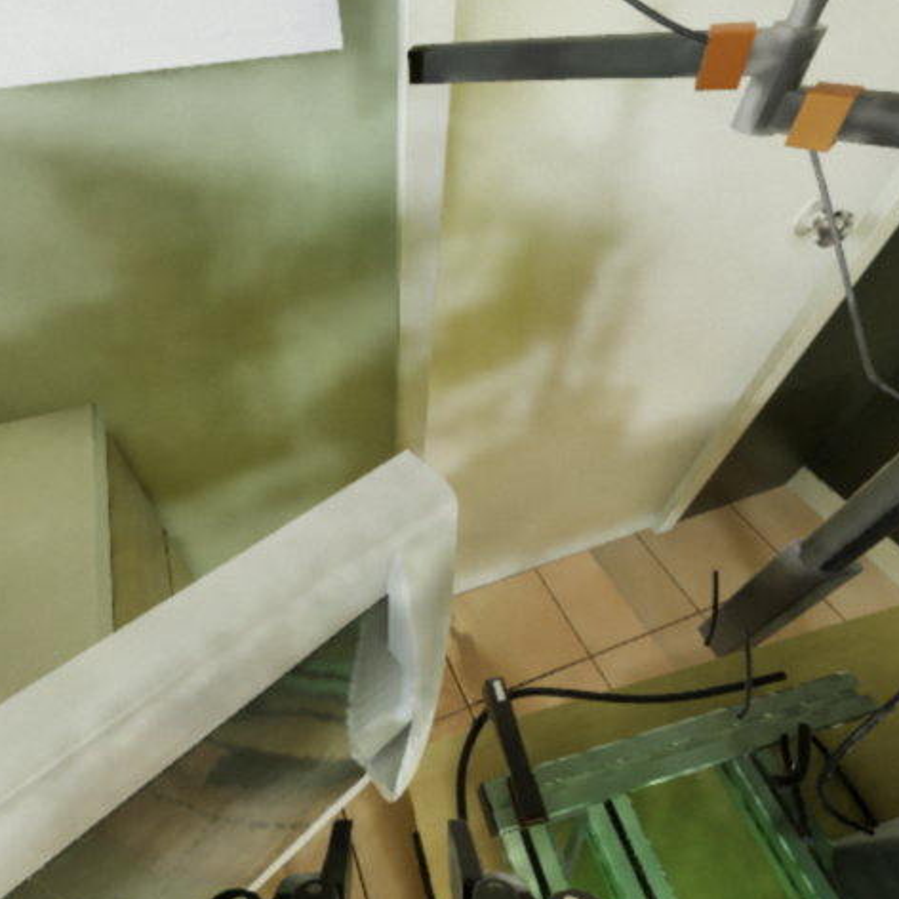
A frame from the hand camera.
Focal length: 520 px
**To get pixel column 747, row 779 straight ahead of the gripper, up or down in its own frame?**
Shift down.

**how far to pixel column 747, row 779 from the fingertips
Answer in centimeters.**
That's about 44.4 cm.

